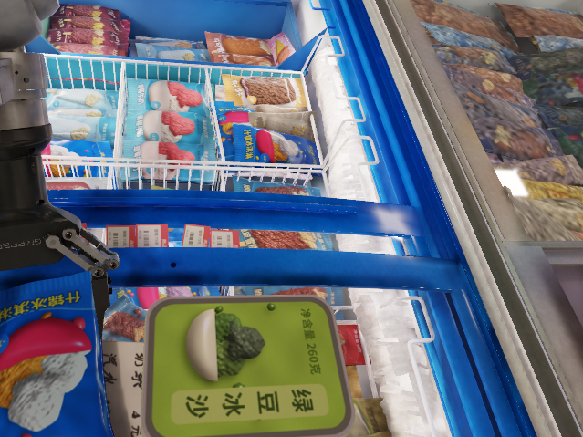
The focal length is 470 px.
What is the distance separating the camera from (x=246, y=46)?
1.156 m

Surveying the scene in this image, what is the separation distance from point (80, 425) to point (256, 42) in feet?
3.291

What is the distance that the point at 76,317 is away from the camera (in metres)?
0.437

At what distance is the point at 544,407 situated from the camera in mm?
546

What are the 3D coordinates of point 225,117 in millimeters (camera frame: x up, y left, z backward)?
(200, 131, -915)

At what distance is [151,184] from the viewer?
2.753 ft

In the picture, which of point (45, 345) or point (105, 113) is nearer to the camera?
point (45, 345)

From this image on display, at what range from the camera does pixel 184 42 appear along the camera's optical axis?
1.153 m

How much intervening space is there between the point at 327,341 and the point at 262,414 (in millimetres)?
93

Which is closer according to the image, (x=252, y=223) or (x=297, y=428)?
(x=297, y=428)

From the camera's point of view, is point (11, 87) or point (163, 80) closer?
point (11, 87)

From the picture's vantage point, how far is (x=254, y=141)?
87.1 cm

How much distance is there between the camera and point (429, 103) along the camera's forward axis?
77.9cm

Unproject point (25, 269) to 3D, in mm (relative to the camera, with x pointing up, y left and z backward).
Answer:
(-53, 276, -471)

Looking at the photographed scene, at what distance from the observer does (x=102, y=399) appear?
41.0 centimetres

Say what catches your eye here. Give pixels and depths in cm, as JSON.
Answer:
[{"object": "green ice cream tub", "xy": [226, 351], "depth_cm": 42.9}, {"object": "blue ice cream packet", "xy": [57, 418], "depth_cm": 38.8}]

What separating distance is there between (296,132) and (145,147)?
0.294 meters

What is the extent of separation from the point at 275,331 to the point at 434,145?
1.399 feet
